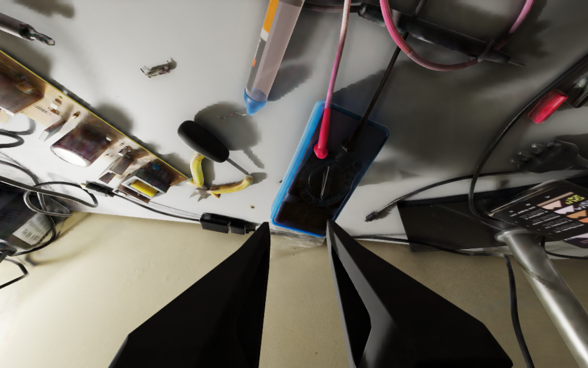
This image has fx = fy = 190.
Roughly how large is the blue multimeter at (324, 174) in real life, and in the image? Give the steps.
Real size ≈ 12.3 cm
Endpoints: (296, 231), (355, 113)
Size in pixels = √((355 − 296)² + (231 − 113)²) = 132 px
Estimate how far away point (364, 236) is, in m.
0.358
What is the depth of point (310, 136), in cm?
15.3
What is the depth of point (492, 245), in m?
0.323
